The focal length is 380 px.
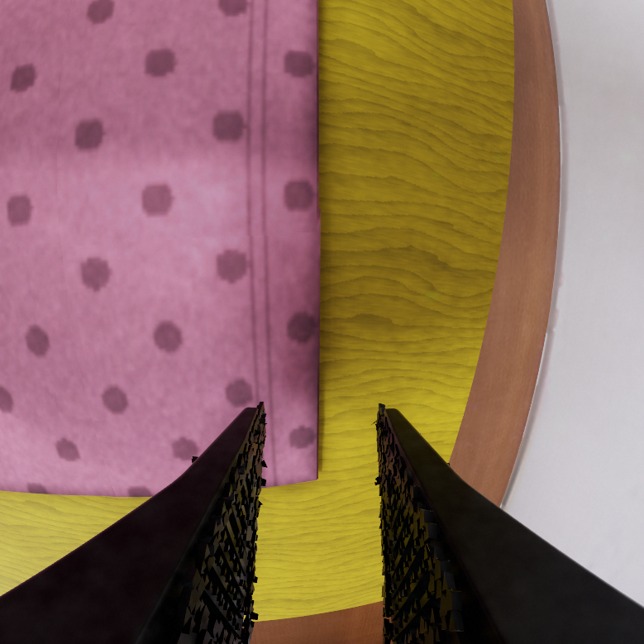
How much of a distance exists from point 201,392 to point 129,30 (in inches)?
3.94

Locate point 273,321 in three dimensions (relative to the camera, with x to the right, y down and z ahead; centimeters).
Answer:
(-1.3, 0.0, 10.2)

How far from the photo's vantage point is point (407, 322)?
120 mm

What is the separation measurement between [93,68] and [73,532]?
0.154 m

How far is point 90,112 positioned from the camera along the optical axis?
0.073 meters

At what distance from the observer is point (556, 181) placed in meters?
0.222

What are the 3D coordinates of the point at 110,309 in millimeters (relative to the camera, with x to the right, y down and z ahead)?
(-55, -2, 89)

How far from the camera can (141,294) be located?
90mm

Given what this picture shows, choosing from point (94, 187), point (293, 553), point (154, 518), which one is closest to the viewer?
point (154, 518)

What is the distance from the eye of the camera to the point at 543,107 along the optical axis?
203 mm

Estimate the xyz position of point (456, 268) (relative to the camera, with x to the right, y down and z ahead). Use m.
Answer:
(0.044, -0.017, 0.120)

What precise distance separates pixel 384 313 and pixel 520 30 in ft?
0.766

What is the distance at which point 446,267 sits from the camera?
0.119 m

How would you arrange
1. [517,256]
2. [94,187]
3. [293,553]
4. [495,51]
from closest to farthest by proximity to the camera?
[94,187] → [495,51] → [293,553] → [517,256]

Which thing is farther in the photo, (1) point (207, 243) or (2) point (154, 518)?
(1) point (207, 243)

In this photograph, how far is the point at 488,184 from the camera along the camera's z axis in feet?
0.376

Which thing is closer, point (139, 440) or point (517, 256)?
point (139, 440)

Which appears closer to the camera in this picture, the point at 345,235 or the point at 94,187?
the point at 94,187

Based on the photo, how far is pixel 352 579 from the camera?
155 mm

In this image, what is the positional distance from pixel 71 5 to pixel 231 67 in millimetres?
51

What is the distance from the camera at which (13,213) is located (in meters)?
0.074

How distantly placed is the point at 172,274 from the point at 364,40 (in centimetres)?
8.6

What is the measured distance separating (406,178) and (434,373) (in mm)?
66
